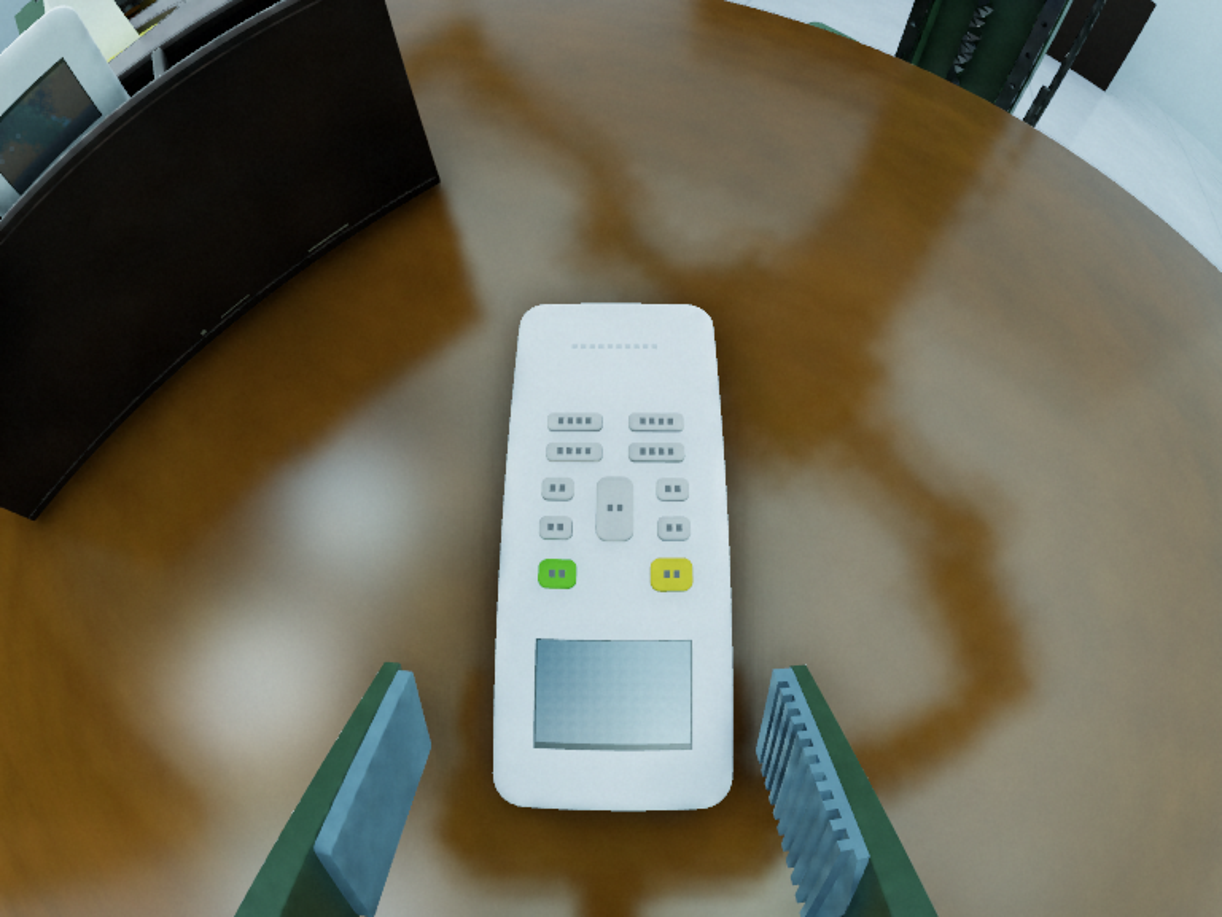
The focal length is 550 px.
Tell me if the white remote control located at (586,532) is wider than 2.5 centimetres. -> Yes.
